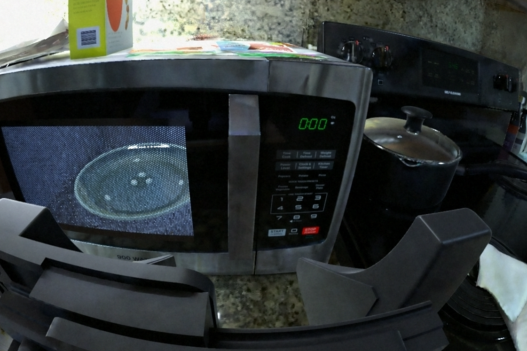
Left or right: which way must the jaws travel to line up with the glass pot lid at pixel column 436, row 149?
right

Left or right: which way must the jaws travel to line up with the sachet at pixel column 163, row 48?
left

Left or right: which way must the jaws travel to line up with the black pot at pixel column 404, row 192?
right

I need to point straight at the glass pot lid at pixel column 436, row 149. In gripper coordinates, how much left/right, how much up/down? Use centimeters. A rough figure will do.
right 31, down 3

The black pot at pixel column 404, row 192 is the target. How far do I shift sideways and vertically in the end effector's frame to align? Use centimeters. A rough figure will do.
right 25, down 9

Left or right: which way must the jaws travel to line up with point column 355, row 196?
right

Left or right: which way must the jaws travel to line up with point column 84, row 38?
left

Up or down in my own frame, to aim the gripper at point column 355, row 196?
down

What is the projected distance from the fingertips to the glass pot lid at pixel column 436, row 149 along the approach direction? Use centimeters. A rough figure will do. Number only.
21

